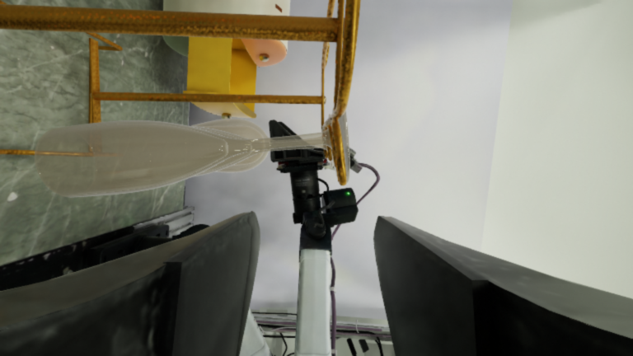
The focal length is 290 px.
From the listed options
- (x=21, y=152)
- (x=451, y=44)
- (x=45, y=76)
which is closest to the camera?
(x=21, y=152)

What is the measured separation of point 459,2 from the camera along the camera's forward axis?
0.80 m

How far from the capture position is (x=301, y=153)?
1.771 ft

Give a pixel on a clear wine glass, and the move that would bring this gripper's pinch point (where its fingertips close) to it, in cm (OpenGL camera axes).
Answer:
[130, 165], offset (-12.6, 1.9, -9.7)

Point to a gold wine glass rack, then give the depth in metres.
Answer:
(170, 21), 0.127 metres

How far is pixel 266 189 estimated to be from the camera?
0.81 m

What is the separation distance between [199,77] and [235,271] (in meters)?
0.50

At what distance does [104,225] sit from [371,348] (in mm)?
730

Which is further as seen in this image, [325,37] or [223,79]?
[223,79]

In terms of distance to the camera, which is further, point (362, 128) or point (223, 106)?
point (362, 128)

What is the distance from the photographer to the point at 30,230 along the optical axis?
0.34m

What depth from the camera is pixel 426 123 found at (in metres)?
0.82

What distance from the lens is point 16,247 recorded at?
0.32m

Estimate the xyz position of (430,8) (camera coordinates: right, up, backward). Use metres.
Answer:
(0.319, 0.474, -0.801)

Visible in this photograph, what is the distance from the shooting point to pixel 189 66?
0.50 meters

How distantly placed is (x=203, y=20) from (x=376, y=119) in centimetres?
73.0

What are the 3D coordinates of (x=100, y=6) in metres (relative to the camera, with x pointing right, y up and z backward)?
(-0.315, 0.250, -0.417)

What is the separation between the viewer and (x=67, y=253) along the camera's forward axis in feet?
1.27

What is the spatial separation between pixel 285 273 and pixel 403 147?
0.50m
